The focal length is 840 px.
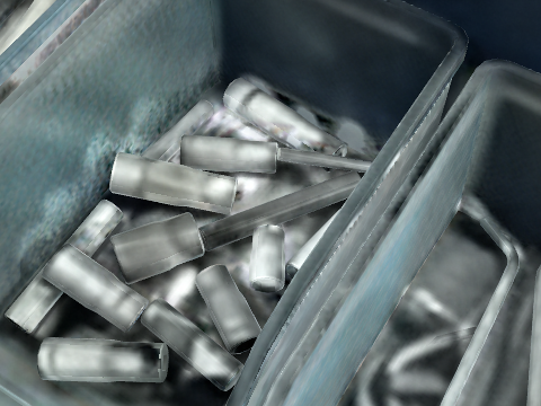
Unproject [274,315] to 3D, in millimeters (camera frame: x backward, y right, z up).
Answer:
(-245, 1, -33)

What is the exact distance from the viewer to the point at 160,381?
0.31m

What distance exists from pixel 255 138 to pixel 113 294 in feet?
0.34

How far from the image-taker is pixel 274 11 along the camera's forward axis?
0.34m

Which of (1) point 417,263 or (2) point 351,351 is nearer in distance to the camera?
(2) point 351,351

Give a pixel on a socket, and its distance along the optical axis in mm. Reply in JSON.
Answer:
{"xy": [123, 359], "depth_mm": 307}

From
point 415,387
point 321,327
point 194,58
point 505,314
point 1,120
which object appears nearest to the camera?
point 321,327

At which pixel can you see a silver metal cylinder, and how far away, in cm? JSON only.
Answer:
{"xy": [175, 324], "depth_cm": 31.4}

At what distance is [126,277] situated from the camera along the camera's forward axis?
1.061ft

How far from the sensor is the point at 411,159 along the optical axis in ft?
1.04

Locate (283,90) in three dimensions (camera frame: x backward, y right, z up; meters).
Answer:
(-0.380, 0.006, 0.051)

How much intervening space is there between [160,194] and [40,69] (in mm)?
72

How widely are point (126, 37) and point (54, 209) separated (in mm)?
72

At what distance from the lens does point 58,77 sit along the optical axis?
29.8 centimetres

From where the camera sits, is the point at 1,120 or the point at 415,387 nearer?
the point at 1,120

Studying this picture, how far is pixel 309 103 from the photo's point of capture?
1.233 feet

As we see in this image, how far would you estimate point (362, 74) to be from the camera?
0.34 m

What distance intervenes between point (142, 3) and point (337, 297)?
5.77 inches

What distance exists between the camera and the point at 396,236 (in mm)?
268
